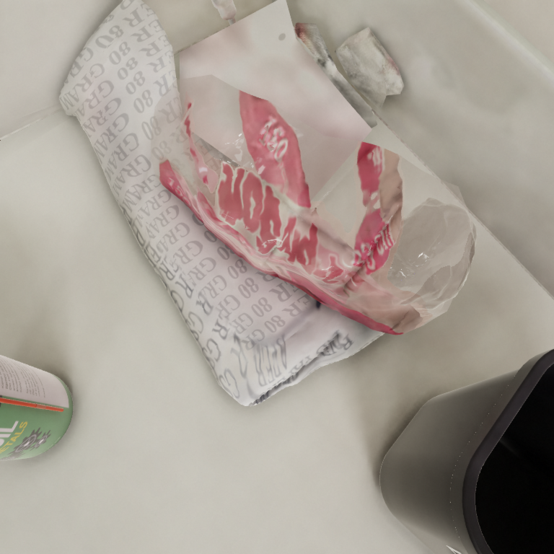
Range to the printed white paper wrap near [286, 336]?
Answer: Approximately 34.1 cm
depth check: pixel [27, 151] beyond pixel [233, 431]? True or false?
Answer: True
I need to know which is nearer the camera, pixel [295, 216] or pixel [422, 392].
Answer: Pixel [295, 216]
quick q: the plastic bag near [305, 171] farther from cam than pixel [17, 86]? True or false?
Answer: False
Guess how far pixel [278, 463] is from the lens.
Answer: Approximately 34.8 cm
From the camera, how far is pixel [550, 125]?
Answer: Approximately 33.0 cm
